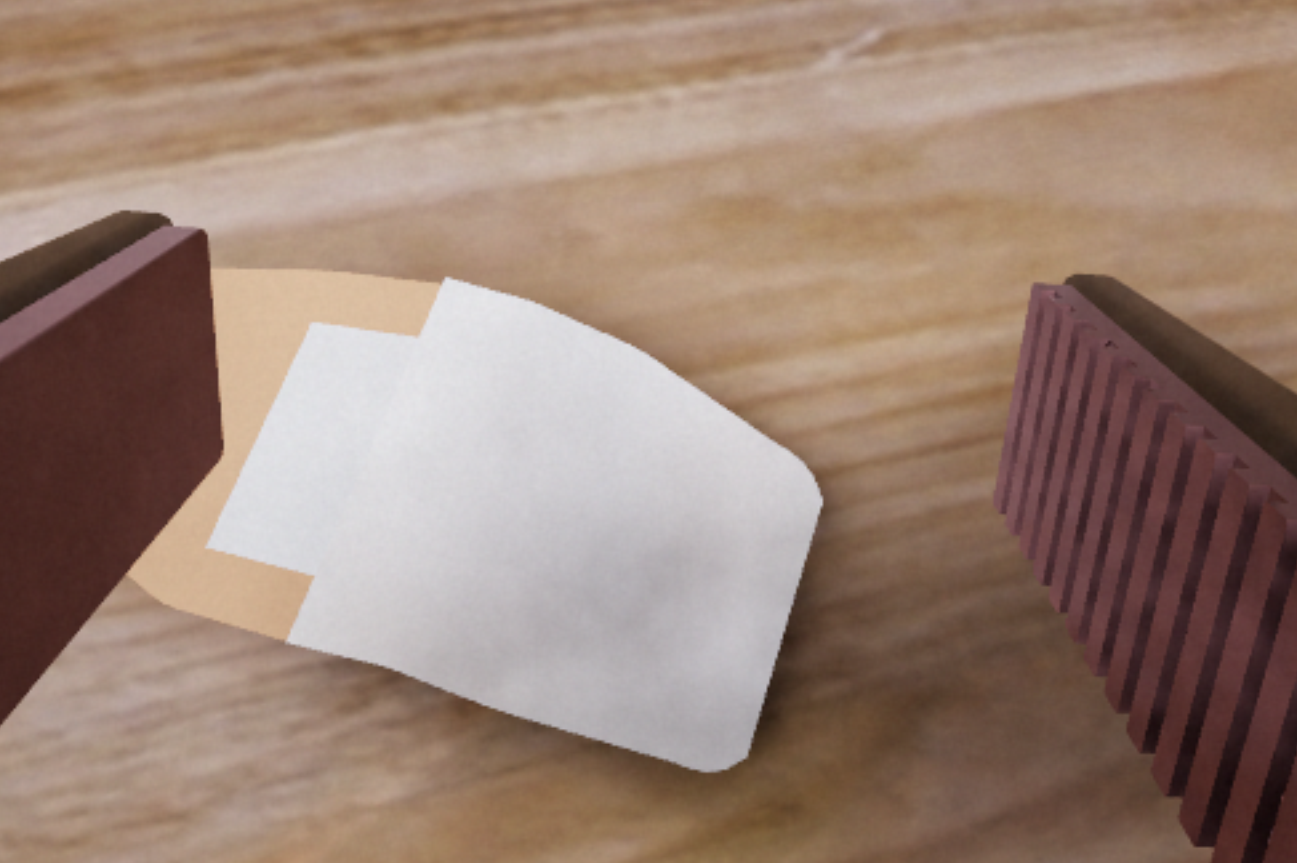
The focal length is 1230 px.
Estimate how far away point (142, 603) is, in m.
0.154
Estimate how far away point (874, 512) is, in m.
0.166
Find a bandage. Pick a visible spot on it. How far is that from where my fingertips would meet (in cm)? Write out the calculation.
Where the fingertips would meet: pixel (622, 345), depth ~ 10.6 cm
Bandage: pixel (419, 520), depth ~ 15.6 cm
Ahead = object depth - fingertip depth = 15.6 - 10.6 = 5.0 cm
Right of the fingertips ~ -2.8 cm
Down from the fingertips ~ 1.8 cm
Total distance = sqrt(ahead**2 + right**2 + down**2) = sqrt(5.0**2 + (-2.8)**2 + 1.8**2) = 6.0 cm
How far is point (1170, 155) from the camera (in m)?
0.188
